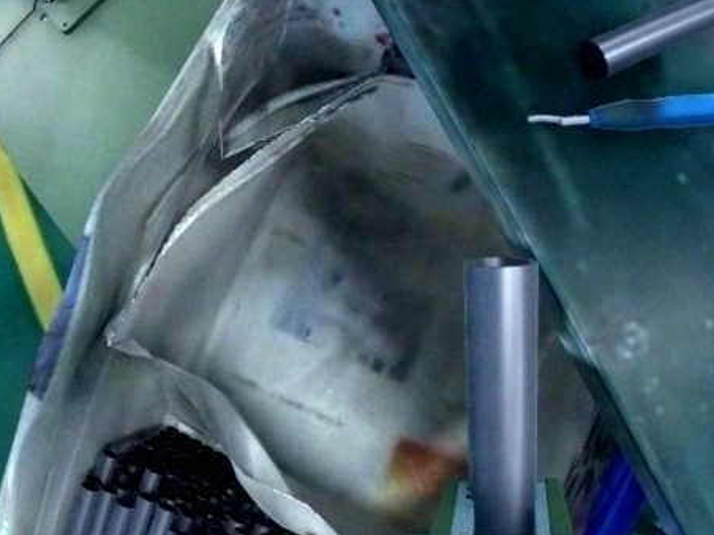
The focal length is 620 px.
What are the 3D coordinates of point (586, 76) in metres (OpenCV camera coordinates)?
(0.086, -0.075, 0.218)

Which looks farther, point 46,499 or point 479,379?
point 46,499

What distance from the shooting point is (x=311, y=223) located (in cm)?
71.0

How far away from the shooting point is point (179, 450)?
64.4cm

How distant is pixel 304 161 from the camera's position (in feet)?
2.317

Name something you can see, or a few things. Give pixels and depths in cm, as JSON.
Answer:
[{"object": "grey rod", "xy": [495, 299], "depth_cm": 12.0}]

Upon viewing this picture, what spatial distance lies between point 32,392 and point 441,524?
1.266ft

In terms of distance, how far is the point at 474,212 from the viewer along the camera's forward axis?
0.654 m

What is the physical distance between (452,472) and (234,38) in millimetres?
523

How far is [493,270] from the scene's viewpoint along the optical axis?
11.9cm

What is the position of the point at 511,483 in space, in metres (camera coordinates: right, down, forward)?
(0.032, 0.047, 0.126)

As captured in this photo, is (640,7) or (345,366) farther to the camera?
(345,366)

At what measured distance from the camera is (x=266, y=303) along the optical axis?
0.708 meters

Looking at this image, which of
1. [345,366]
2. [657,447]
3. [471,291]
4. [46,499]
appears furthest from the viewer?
[345,366]

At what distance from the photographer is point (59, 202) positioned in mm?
781

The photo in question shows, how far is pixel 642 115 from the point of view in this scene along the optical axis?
8.04 inches

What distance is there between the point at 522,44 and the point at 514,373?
148 mm

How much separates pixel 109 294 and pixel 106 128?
46.3cm
